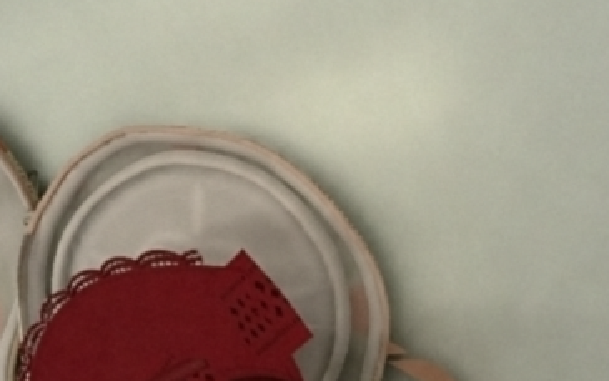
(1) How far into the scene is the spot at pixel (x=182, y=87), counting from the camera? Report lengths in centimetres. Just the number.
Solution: 22.2
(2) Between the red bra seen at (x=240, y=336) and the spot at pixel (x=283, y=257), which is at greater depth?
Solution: spot at pixel (x=283, y=257)
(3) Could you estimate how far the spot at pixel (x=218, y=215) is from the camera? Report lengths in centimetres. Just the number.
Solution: 21.3
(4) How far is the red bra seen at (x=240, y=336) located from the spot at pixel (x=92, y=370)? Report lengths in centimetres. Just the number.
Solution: 6.5
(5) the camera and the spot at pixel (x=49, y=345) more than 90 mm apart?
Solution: yep
